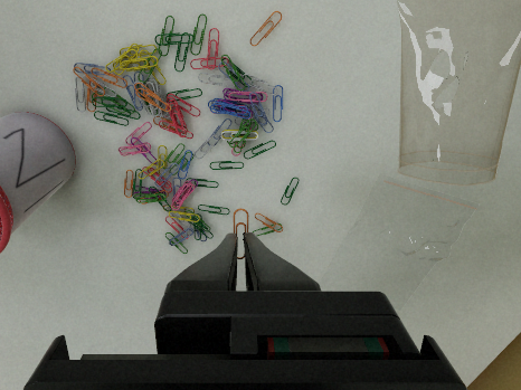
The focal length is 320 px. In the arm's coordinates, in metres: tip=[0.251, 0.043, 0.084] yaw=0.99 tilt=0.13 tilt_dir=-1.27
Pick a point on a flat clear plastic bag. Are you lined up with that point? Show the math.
Flat clear plastic bag: pixel (395, 246)
Spot straight below the gripper: (251, 150)
Error right in the picture ≈ 0.140 m
Error up in the picture ≈ -0.093 m
Picture right, in the arm's axes = (cos(yaw), sin(yaw)) = (cos(0.99), sin(0.99)) = (0.549, 0.836)
Picture up, in the arm's axes = (-sin(yaw), cos(yaw)) = (-0.836, 0.549)
Move = error right · picture right + error up · picture up = 0.140 · (0.549, 0.836) + (-0.093) · (-0.836, 0.549) = (0.155, 0.066) m
Goal = tip + move = (0.251, 0.043) + (0.155, 0.066) = (0.406, 0.109) m
Length of the move = √(0.155² + 0.066²) = 0.168 m
Lined up (within 0.02 m)? 0.168 ≥ 0.02, so no
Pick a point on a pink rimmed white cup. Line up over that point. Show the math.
Pink rimmed white cup: pixel (21, 161)
Spot straight below the gripper: (251, 150)
Error right in the picture ≈ -0.169 m
Error up in the picture ≈ 0.010 m (as if seen from straight overhead; perspective puts the point's pixel below the landing spot)
Picture right, in the arm's axes = (cos(yaw), sin(yaw)) = (cos(0.99), sin(0.99)) = (0.549, 0.836)
Picture up, in the arm's axes = (-sin(yaw), cos(yaw)) = (-0.836, 0.549)
Move = error right · picture right + error up · picture up = -0.169 · (0.549, 0.836) + 0.010 · (-0.836, 0.549) = (-0.101, -0.136) m
Goal = tip + move = (0.251, 0.043) + (-0.101, -0.136) = (0.150, -0.093) m
Length of the move = √((-0.101)² + (-0.136)²) = 0.169 m
Lined up before moving (within 0.02 m)? 0.169 ≥ 0.02, so no
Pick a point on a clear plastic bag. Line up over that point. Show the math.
Clear plastic bag: pixel (477, 62)
Spot straight below the gripper: (251, 150)
Error right in the picture ≈ 0.150 m
Error up in the picture ≈ 0.084 m
Picture right, in the arm's axes = (cos(yaw), sin(yaw)) = (cos(0.99), sin(0.99)) = (0.549, 0.836)
Picture up, in the arm's axes = (-sin(yaw), cos(yaw)) = (-0.836, 0.549)
Move = error right · picture right + error up · picture up = 0.150 · (0.549, 0.836) + 0.084 · (-0.836, 0.549) = (0.012, 0.172) m
Goal = tip + move = (0.251, 0.043) + (0.012, 0.172) = (0.263, 0.215) m
Length of the move = √(0.012² + 0.172²) = 0.172 m
Lined up before moving (within 0.02 m)? 0.172 ≥ 0.02, so no
